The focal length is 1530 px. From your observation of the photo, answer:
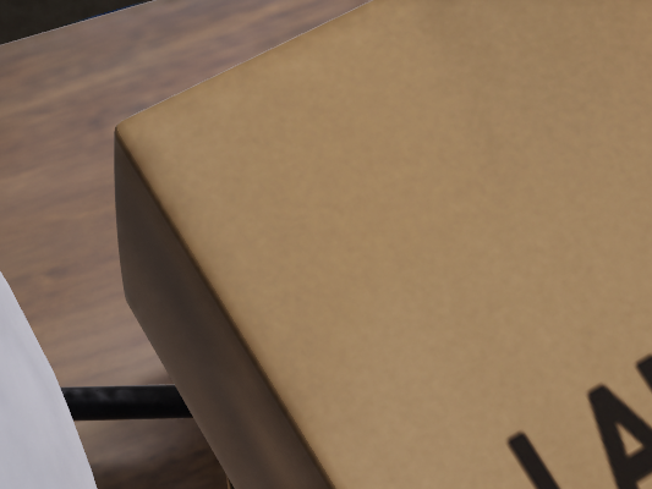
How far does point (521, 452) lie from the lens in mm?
197

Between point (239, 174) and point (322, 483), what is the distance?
0.04m

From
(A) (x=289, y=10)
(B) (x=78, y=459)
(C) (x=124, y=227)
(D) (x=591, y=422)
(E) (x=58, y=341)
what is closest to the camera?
(B) (x=78, y=459)

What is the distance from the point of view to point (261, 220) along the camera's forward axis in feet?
0.67

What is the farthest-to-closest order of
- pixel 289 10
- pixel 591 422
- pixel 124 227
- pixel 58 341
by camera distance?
1. pixel 289 10
2. pixel 58 341
3. pixel 124 227
4. pixel 591 422

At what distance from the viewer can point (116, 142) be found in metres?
0.21

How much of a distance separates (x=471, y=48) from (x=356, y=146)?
0.02 m

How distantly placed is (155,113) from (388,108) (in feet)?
0.10

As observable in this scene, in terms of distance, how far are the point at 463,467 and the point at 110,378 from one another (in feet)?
0.70

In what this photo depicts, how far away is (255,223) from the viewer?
203mm

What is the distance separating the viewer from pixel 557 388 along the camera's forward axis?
0.20 meters

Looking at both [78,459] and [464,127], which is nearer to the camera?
[78,459]

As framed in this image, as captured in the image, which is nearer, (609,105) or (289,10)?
(609,105)

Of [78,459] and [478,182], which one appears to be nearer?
[78,459]

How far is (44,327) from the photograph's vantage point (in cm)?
40.0

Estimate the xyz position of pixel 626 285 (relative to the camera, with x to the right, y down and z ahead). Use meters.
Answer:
(0.041, 0.006, 0.206)

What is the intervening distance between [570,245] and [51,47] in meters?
0.25

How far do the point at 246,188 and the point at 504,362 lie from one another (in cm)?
4.1

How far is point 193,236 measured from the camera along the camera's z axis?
20.1 cm

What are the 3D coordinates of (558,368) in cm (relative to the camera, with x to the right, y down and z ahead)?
(3.1, 1.6, 20.1)

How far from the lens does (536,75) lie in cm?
21.4

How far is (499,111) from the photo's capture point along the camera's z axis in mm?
211

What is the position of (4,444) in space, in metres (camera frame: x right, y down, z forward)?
(-0.019, 0.012, 0.090)
